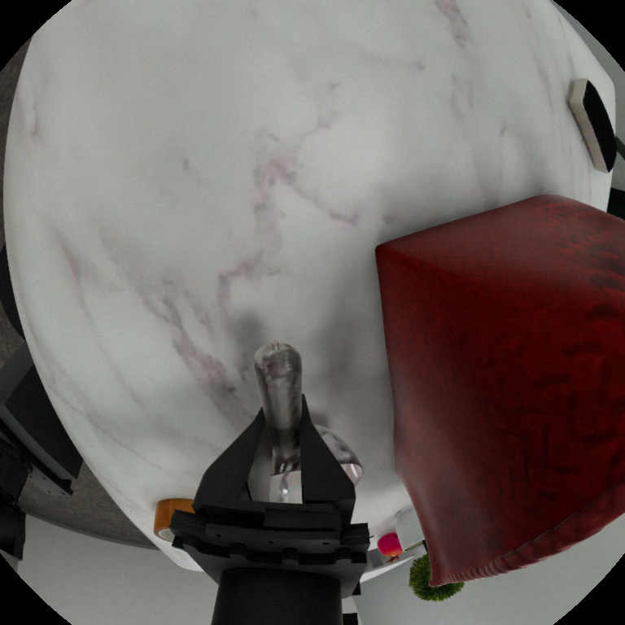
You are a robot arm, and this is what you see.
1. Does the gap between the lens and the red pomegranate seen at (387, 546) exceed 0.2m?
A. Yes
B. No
A.
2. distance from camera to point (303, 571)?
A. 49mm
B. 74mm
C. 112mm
B.
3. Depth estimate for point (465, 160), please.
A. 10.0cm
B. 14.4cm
B.
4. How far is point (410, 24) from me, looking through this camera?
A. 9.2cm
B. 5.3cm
A.
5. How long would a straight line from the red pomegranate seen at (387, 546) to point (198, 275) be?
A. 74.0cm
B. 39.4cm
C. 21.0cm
A.
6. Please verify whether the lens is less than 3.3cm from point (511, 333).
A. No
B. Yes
A.
